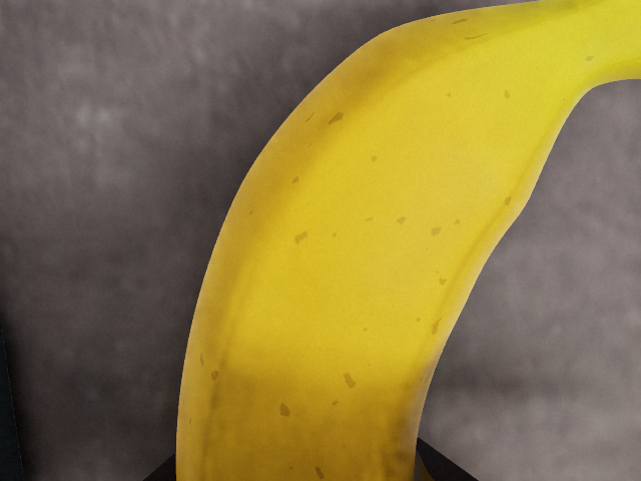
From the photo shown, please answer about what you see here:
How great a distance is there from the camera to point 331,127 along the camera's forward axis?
0.259ft

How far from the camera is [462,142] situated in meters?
0.075

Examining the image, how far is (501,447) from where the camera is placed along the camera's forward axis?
135 millimetres

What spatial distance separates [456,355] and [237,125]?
0.065 meters

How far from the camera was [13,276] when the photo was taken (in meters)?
0.139

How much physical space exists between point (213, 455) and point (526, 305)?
7.2 centimetres

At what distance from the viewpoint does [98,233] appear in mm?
136

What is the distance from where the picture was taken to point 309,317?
8.1 cm

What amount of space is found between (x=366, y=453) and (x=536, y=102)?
51 mm

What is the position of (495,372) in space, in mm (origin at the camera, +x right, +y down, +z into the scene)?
(36, 27, 133)

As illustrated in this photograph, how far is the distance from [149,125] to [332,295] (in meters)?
0.069

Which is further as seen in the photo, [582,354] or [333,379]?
[582,354]

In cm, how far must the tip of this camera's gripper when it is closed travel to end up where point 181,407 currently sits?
3.4

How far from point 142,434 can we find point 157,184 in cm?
5.6

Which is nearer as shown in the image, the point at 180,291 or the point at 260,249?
the point at 260,249

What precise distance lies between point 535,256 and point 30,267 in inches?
4.18

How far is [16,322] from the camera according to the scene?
0.462ft

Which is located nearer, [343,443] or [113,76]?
[343,443]

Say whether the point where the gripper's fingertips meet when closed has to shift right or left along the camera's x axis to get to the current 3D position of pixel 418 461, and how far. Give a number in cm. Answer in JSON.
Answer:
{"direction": "right", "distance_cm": 2.1}

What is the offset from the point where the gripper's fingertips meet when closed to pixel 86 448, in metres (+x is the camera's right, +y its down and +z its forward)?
(-0.049, 0.003, 0.023)

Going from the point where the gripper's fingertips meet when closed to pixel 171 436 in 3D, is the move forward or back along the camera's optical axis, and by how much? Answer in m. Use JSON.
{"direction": "forward", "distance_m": 0.020}

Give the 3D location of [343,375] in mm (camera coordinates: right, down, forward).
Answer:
(3, 18, 83)

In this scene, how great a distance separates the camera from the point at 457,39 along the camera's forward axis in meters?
0.077

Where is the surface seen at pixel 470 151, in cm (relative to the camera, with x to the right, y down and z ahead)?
(1.8, -1.0, 7.6)

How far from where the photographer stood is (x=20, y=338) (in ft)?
0.464
